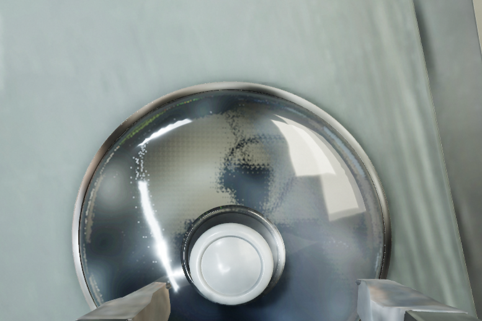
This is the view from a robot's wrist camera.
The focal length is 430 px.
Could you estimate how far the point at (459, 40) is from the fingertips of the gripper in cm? 11.6 centimeters from the fingertips.
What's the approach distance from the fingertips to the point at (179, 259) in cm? Around 2.7 centimeters forward.
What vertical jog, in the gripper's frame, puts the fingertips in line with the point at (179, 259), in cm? It's 1.1 centimeters down.
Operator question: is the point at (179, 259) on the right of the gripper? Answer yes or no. No
